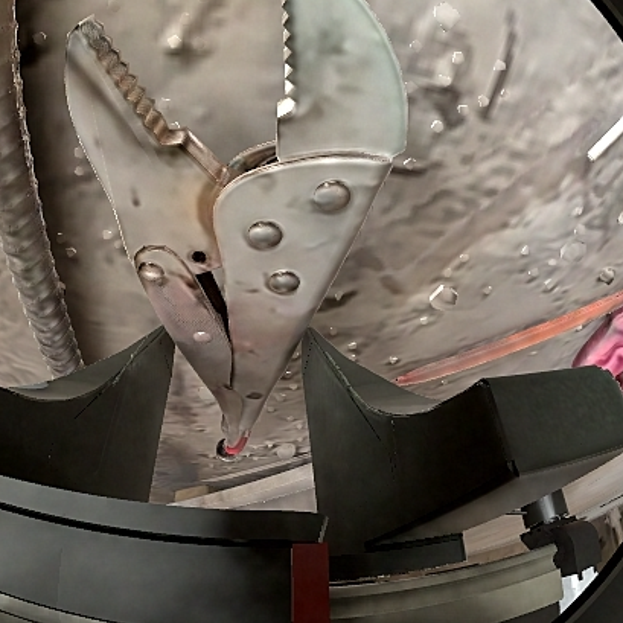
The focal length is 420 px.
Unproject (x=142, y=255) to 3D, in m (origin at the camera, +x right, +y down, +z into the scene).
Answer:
(-0.043, -0.014, 0.100)

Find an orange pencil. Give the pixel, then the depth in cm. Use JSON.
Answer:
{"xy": [412, 376], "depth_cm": 22.9}

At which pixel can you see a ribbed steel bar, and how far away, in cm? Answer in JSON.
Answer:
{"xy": [8, 198], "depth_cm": 10.3}

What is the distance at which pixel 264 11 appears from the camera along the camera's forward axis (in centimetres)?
9.1

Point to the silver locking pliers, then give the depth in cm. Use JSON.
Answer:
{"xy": [279, 255], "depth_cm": 10.1}

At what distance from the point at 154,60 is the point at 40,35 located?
0.036 m

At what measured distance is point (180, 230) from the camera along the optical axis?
0.314ft

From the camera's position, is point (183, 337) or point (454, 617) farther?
point (183, 337)

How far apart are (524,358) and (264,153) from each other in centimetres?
22.5

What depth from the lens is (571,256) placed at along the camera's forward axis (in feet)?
0.558

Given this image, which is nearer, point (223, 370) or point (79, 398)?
point (79, 398)

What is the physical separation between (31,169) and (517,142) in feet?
0.540

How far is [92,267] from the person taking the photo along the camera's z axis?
15.5 centimetres

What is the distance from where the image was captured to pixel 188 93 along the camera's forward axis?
4.22 inches

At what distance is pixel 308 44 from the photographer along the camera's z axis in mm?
63

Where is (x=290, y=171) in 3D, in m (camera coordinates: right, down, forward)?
(-0.004, -0.028, 0.082)

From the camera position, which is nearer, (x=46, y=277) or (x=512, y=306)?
(x=46, y=277)

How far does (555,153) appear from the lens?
13.4cm

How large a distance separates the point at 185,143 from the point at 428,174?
0.090 m

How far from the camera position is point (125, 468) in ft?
0.311

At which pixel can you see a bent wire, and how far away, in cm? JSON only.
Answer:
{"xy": [613, 131], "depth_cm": 12.1}
